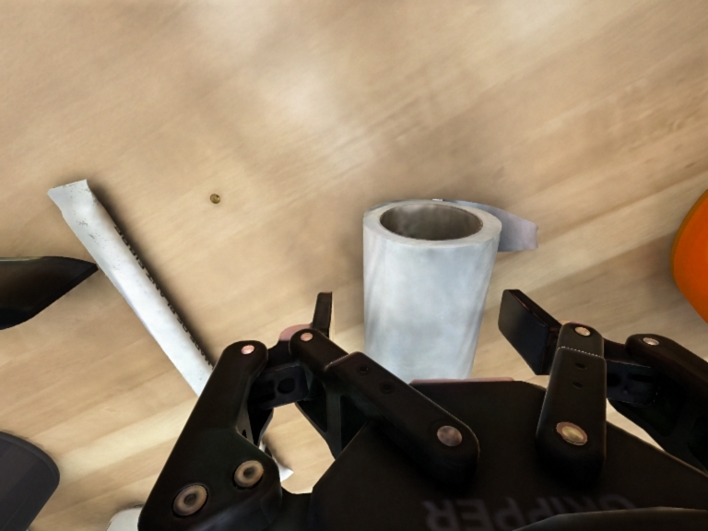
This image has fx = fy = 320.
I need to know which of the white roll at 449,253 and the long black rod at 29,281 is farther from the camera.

long black rod

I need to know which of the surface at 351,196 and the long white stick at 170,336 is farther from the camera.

long white stick at 170,336

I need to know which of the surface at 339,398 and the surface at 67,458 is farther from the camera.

surface at 67,458

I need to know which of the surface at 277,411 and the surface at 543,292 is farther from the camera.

surface at 277,411

